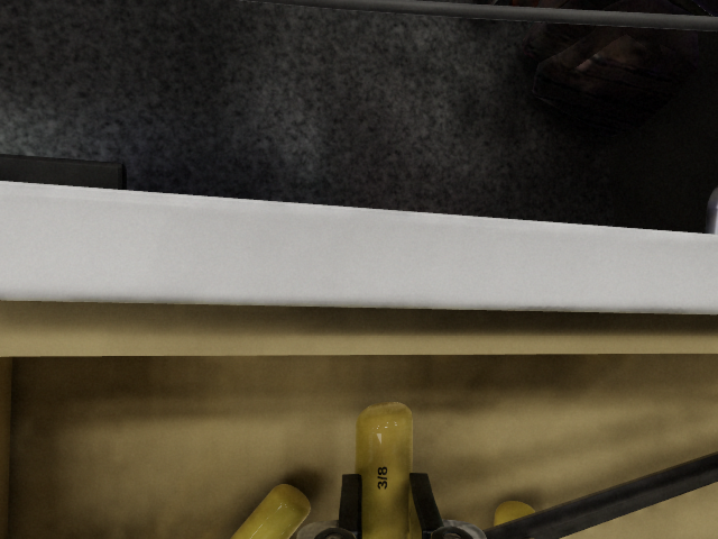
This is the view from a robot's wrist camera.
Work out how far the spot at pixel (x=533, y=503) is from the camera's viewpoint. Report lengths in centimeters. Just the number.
23.1
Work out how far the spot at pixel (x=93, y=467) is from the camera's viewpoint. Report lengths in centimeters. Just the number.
18.1
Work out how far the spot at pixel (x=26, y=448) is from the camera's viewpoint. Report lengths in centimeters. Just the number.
17.5
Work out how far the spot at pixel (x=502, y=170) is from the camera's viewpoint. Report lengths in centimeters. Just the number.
100.6
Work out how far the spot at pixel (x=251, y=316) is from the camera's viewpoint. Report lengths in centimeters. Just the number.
9.8
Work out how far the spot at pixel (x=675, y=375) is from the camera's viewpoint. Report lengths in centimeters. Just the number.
24.9
